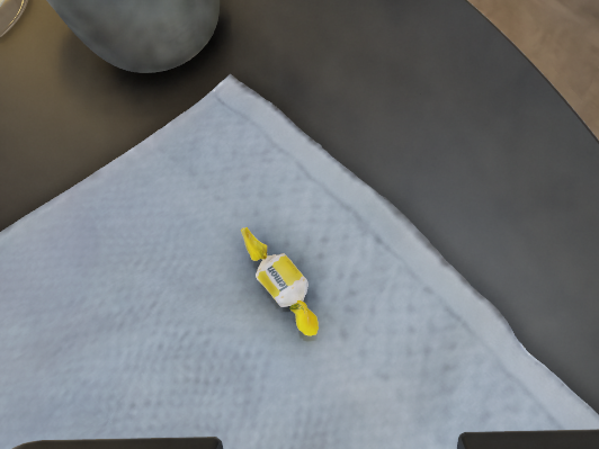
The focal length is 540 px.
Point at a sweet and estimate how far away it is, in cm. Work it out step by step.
Pixel: (282, 268)
Endpoints: (241, 229), (318, 323)
Size in the image = √((318 − 241)² + (323 − 229)²) = 122 px
Real size ≈ 5.2 cm
Distance from the camera = focal length × real size / size in the image = 540 × 5.2 / 122 = 23.0 cm
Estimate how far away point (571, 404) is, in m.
0.208
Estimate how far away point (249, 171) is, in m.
0.259
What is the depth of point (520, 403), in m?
0.209
